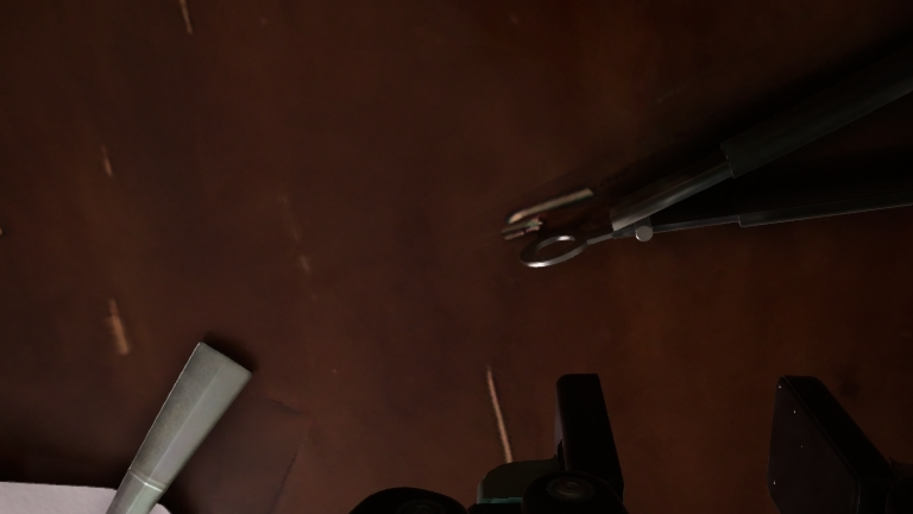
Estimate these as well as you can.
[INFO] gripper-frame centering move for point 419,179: left: 2.1 inches, up: 0.4 inches
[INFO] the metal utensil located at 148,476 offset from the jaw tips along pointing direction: 6.1 inches
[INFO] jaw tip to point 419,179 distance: 6.2 inches
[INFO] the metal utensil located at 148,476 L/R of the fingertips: left
